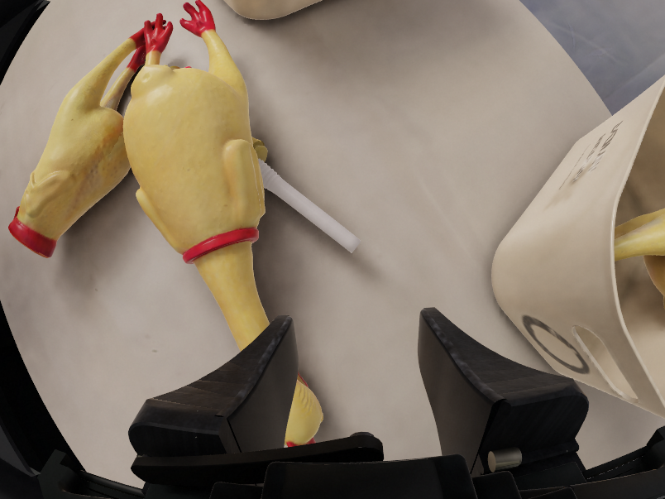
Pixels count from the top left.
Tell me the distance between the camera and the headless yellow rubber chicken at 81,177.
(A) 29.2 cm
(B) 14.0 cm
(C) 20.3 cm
(C)
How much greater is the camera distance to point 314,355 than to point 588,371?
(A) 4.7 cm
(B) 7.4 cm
(B)
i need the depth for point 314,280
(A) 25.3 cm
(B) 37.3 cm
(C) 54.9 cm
(A)
